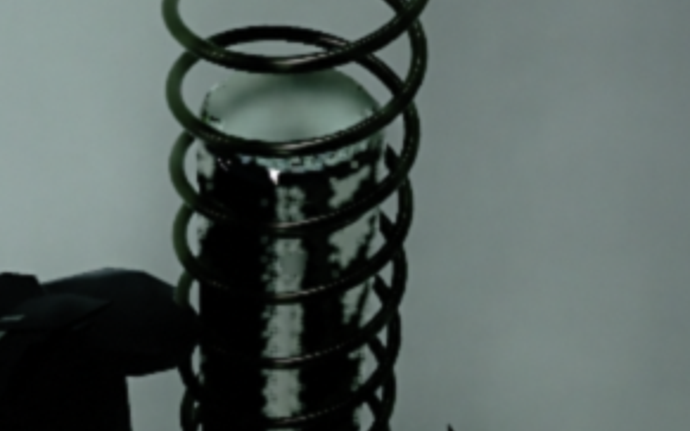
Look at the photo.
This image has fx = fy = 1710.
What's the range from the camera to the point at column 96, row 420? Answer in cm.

Around 11.4 centimetres.

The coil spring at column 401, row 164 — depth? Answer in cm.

I'd say 10.6 centimetres.

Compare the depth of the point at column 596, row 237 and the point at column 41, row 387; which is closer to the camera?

Looks like the point at column 41, row 387.

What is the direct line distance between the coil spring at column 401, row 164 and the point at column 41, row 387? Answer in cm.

approx 2.6 centimetres

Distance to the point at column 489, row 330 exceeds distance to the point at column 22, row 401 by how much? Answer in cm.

7.8 centimetres.

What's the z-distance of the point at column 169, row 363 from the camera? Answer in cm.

About 11.4 centimetres.

